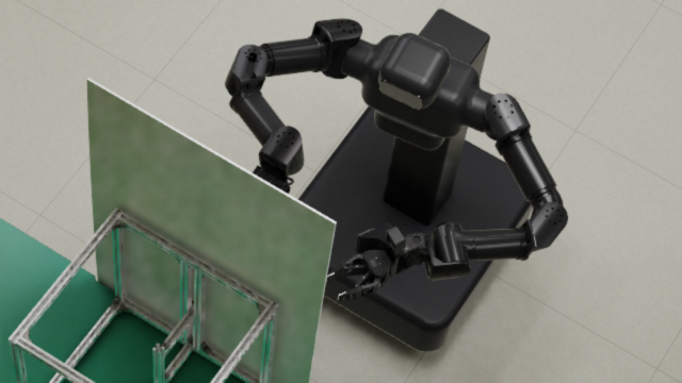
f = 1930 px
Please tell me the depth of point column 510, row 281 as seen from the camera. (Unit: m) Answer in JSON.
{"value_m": 5.82}
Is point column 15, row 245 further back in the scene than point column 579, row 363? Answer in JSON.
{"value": false}
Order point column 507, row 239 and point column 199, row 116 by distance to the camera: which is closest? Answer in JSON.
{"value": "point column 507, row 239"}
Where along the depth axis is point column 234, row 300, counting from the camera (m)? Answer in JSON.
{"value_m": 4.42}
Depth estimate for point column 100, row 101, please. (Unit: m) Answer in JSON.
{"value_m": 4.07}
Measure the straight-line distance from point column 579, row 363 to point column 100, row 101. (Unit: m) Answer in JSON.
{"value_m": 2.15}
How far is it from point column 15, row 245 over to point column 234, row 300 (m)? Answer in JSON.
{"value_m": 0.70}
